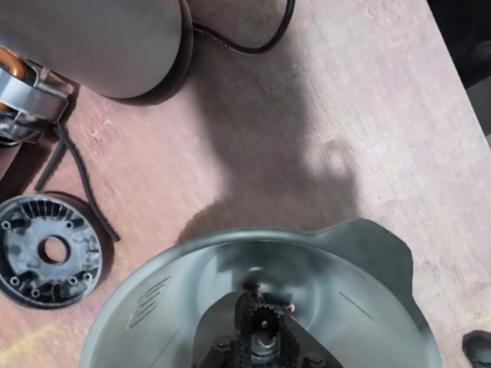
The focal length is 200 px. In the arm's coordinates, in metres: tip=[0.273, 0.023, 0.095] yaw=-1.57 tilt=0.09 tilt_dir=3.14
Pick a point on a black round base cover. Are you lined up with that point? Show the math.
Black round base cover: pixel (47, 280)
Where the gripper would land: (262, 279)
Error right in the picture ≈ -0.201 m
Error up in the picture ≈ -0.001 m
Picture right, in the arm's axes = (cos(yaw), sin(yaw)) = (cos(-1.57), sin(-1.57)) = (0.001, -1.000)
Picture up, in the arm's axes = (-sin(yaw), cos(yaw)) = (1.000, 0.001)
Move = error right × picture right + error up × picture up = -0.201 × (0.001, -1.000) + (-0.001) × (1.000, 0.001) = (-0.001, 0.201) m
New position = tip + move = (0.273, 0.023) + (-0.001, 0.201) = (0.272, 0.224) m
Length of the move = √((-0.001)² + 0.201²) = 0.201 m
Lined up (within 0.02 m)? 0.201 ≥ 0.02, so no
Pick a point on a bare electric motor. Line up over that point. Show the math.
Bare electric motor: pixel (38, 98)
Where the gripper would land: (262, 279)
Error right in the picture ≈ -0.165 m
Error up in the picture ≈ 0.151 m
Picture right, in the arm's axes = (cos(yaw), sin(yaw)) = (cos(-1.57), sin(-1.57)) = (0.001, -1.000)
Picture up, in the arm's axes = (-sin(yaw), cos(yaw)) = (1.000, 0.001)
Move = error right × picture right + error up × picture up = -0.165 × (0.001, -1.000) + 0.151 × (1.000, 0.001) = (0.151, 0.165) m
New position = tip + move = (0.273, 0.023) + (0.151, 0.165) = (0.424, 0.188) m
Length of the move = √(0.151² + 0.165²) = 0.224 m
Lined up already (within 0.02 m)? 0.224 ≥ 0.02, so no
